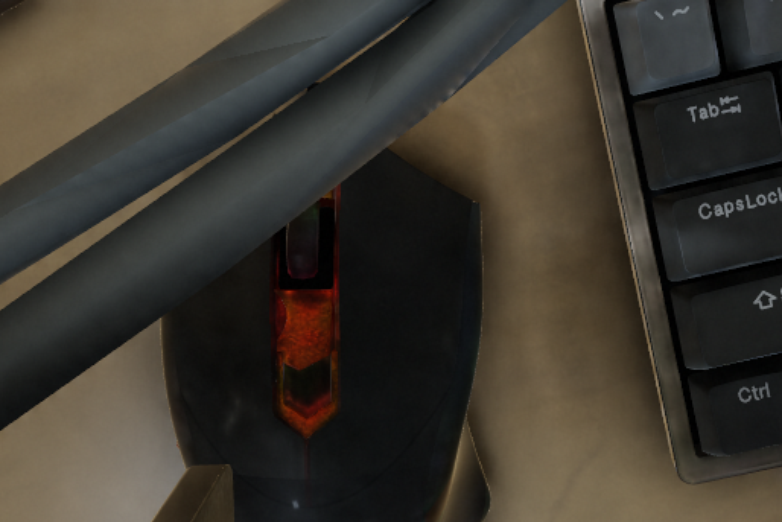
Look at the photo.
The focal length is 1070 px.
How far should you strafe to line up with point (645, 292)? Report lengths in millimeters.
30 millimeters to the right to line up with point (645, 292).
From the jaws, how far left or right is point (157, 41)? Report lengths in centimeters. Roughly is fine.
Roughly 7 centimeters to the left for point (157, 41).
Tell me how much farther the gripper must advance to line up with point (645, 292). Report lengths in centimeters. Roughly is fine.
Point (645, 292): 4 centimeters.
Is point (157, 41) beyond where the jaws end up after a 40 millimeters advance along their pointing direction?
Yes.
